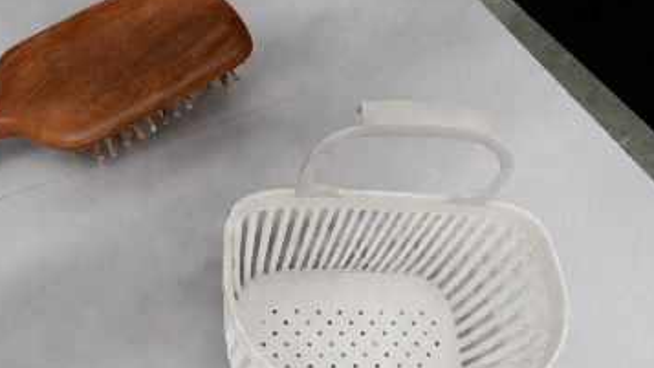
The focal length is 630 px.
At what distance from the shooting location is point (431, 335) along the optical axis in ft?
1.075

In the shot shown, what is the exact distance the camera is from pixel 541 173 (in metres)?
0.415

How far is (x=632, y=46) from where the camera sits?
4.357 feet

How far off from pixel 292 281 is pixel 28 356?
0.124 meters

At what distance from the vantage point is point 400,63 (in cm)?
44.4

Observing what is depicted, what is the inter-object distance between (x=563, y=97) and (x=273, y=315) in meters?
0.282

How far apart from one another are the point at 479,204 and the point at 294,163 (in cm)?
13.6

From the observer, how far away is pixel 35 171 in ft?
1.110

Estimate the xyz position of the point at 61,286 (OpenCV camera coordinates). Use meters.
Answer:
(-0.126, 0.048, 0.308)

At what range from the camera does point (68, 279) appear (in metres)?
0.311

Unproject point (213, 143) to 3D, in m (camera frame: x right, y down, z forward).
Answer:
(-0.066, -0.024, 0.372)

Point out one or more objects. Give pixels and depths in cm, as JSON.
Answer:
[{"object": "brown wooden hairbrush", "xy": [171, 48], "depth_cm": 33.9}]

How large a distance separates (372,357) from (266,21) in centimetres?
24.5

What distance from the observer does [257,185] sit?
0.362 meters

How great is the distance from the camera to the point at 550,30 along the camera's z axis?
148.9cm
